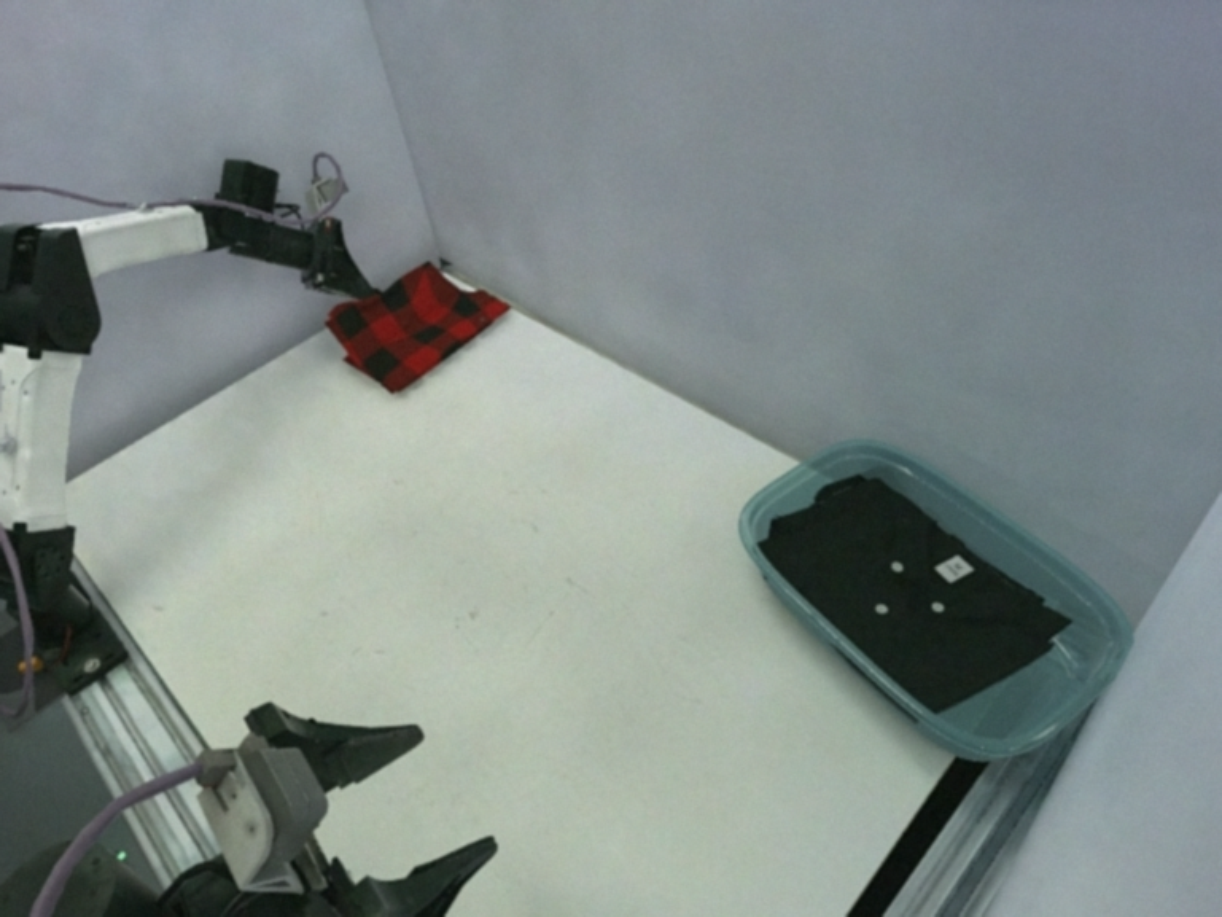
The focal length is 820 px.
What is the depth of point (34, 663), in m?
0.905
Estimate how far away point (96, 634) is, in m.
0.946
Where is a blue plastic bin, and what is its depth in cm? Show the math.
Position in the image: (969, 723)
Opposite edges: (798, 464), (1071, 719)
Span in the image = √((1071 - 798)² + (719 - 464)²) = 374 px
True span ≈ 35.6 cm
Depth = focal length · true span / span in the image = 820 · 35.6 / 374 = 78.1 cm
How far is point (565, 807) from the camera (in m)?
0.752
